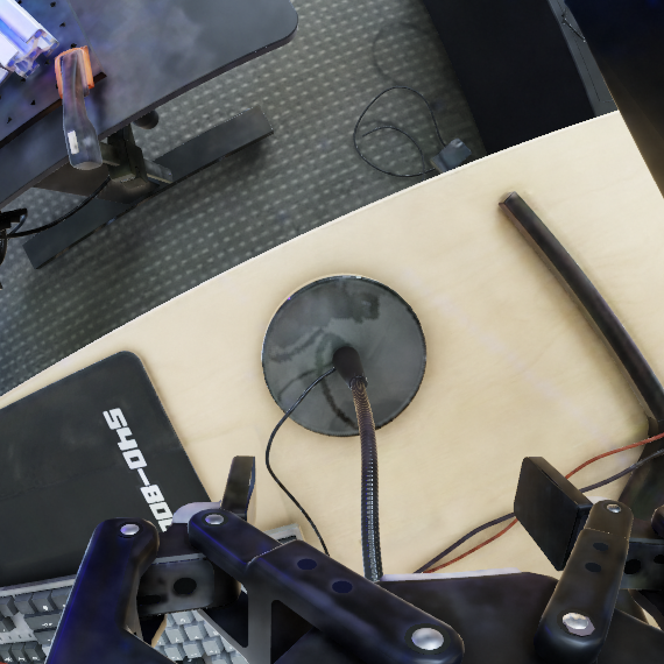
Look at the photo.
the black desk lamp @ x=380, y=317 z-depth: 36 centimetres
real distance the black desk lamp @ x=380, y=317 to the spot at x=310, y=619: 29 centimetres
distance to the spot at x=501, y=564 minus distance to the spot at x=550, y=482: 29 centimetres
sensor-to-spot at x=310, y=619 distance: 7 centimetres
depth of the spot at x=285, y=474: 40 centimetres
the spot at x=457, y=509 observed depth: 41 centimetres
